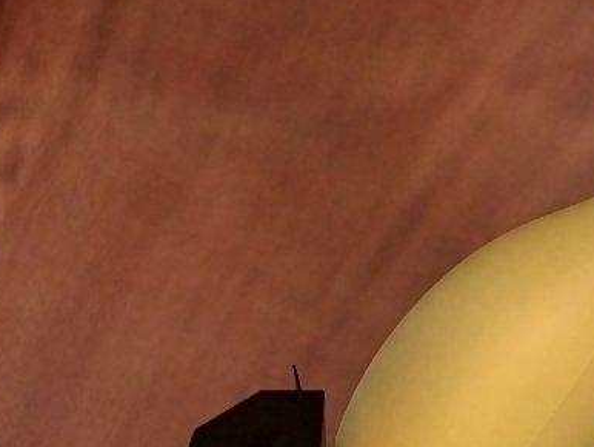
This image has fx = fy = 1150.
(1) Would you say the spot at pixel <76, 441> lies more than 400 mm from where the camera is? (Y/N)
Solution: N.
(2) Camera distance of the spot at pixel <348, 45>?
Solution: It's roughly 141 mm from the lens.
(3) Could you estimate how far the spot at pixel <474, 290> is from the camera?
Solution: 92 mm, roughly.
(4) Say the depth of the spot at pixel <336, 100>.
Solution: Estimated at 145 mm.
